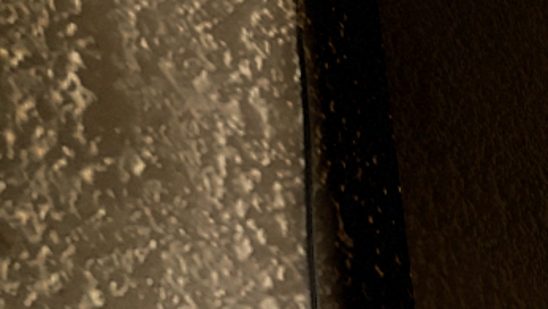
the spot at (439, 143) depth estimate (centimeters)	42.8
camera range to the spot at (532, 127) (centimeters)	51.8
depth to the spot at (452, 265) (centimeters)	39.5
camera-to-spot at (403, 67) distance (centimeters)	42.9
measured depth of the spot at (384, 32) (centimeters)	42.8
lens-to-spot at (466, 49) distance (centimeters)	48.9
